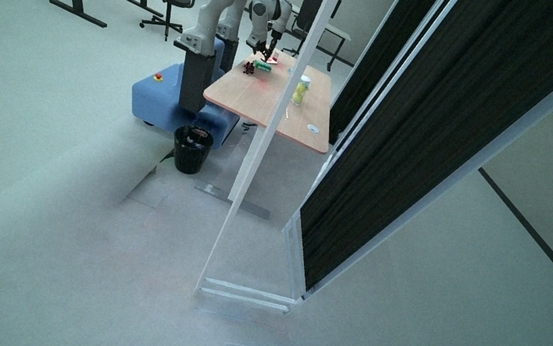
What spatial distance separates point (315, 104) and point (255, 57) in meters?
0.64

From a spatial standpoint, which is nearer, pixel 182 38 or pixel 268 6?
pixel 268 6

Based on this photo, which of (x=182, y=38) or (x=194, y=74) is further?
(x=194, y=74)

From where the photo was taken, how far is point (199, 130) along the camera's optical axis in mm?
1696

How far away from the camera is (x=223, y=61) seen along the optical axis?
1916 millimetres

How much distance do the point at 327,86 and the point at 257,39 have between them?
34.86 inches

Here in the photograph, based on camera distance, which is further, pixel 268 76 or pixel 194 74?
pixel 268 76

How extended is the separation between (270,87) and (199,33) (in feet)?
1.66

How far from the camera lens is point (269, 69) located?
169.6 cm

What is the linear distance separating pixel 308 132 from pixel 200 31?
0.85 metres

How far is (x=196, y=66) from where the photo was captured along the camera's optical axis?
1.47 m

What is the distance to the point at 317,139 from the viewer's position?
50.50 inches

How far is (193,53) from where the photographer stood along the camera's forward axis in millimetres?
1414

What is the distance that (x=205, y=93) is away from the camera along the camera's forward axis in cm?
116.1

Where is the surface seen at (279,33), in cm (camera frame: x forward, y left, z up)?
(162.5, -2.2, 95.6)

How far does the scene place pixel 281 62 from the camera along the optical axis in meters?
2.01

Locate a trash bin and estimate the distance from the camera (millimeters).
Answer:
(183,158), 1575 millimeters

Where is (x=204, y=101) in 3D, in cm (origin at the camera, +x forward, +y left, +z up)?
(171.3, 52.4, 51.8)
